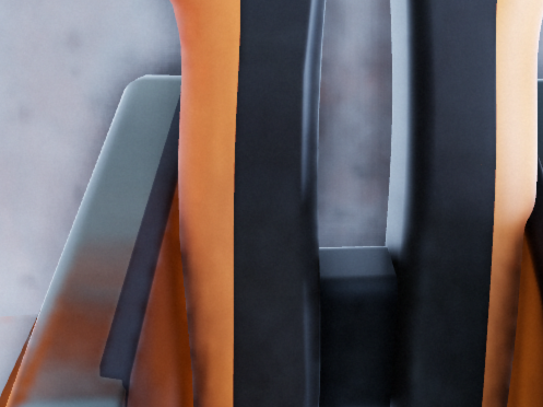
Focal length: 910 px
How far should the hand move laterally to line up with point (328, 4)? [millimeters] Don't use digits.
Left: two millimetres.
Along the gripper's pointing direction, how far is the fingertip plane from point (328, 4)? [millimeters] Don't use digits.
Eight millimetres.
